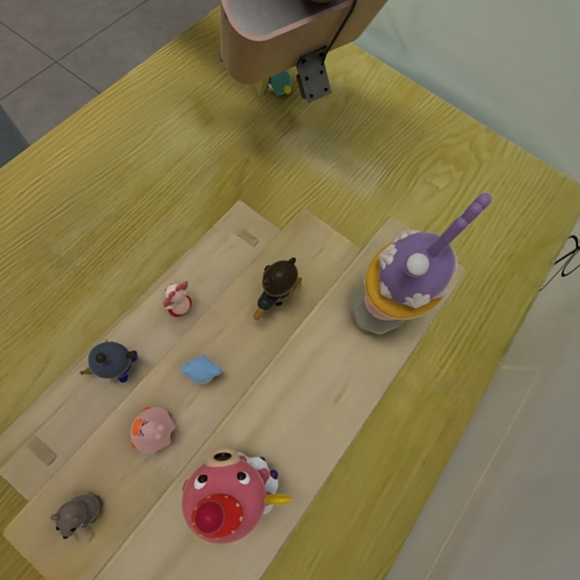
> what length is the grey figurine at (79,510)
Around 3.0 centimetres.
> Need the closer of the small pink duck figurine at (155,429) and the blue figurine at (111,362) to the camera.
The small pink duck figurine.
> Tell which is farther away: the dark figurine at (275,275) or the purple pink figurine at (401,273).
The dark figurine.
> Looking at the picture, what's the actual width of the light blue figurine at (205,367)?
Around 1.8 centimetres.
